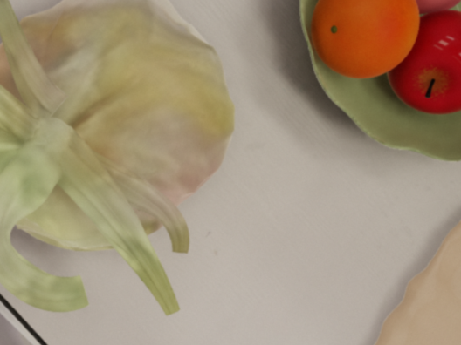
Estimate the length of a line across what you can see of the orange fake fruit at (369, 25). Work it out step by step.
Physical size ≈ 7.3 cm
Edge pixels: (318, 0), (411, 47)
Size in the image = √((411 - 318)² + (47 - 0)²) = 104 px
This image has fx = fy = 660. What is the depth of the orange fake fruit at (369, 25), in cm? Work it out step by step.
Depth = focal length · physical size / size in the image = 660 · 7.3 / 104 = 46.3 cm
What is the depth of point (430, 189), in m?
0.553
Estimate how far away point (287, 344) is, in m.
0.549
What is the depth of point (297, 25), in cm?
54.0
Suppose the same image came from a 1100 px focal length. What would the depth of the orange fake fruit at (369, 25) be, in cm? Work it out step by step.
Depth = focal length · physical size / size in the image = 1100 · 7.3 / 104 = 77.2 cm
